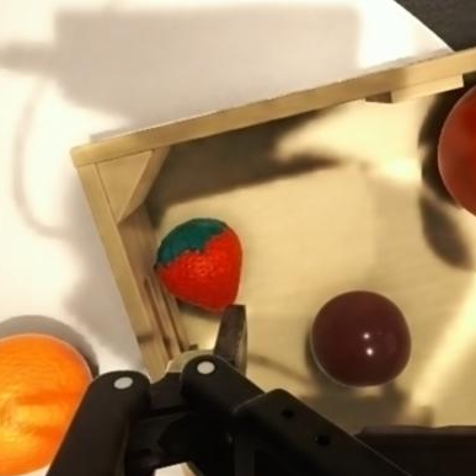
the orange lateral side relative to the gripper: left
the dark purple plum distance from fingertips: 0.059 meters
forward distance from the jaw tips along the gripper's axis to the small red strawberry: 0.053 meters
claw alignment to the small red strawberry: left by 0.066 meters / up by 0.006 meters
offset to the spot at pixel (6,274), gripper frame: left by 0.189 meters / down by 0.020 meters / forward by 0.090 meters
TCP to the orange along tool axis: 0.029 meters
